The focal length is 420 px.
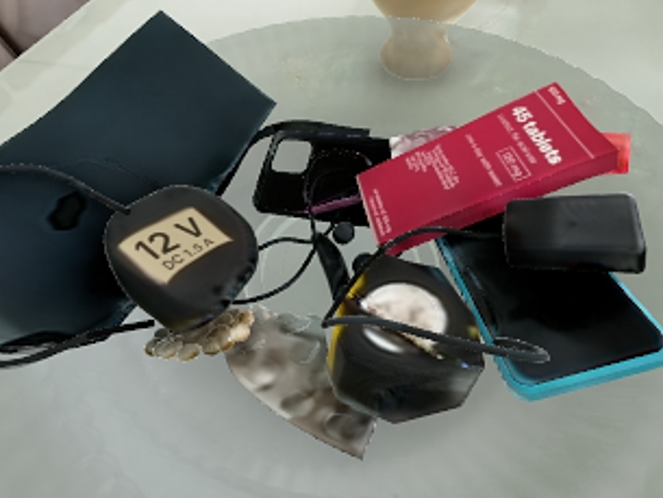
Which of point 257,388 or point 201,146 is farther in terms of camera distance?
point 201,146

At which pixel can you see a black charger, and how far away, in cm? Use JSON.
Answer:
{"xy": [194, 255], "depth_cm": 23.4}

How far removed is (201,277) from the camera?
22.8 cm

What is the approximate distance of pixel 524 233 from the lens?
22.0 centimetres

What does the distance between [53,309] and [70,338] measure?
0.016m

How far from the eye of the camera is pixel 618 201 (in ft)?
0.711

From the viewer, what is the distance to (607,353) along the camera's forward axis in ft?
0.632

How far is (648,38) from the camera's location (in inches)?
17.66

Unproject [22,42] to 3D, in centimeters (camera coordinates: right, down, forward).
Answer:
(-54.0, -36.2, 64.9)

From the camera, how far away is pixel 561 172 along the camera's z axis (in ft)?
0.763

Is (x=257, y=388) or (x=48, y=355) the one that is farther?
(x=257, y=388)

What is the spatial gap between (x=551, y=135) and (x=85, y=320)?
0.892 ft

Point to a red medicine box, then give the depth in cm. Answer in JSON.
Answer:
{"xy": [520, 144], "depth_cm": 24.7}

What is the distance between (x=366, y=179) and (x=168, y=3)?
47.9cm

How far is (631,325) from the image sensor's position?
0.197 metres

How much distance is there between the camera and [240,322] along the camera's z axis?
229mm

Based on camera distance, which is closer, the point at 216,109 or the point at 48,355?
the point at 48,355

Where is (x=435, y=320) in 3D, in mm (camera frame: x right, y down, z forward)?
(48, 32, 210)

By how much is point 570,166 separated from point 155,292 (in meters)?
0.232
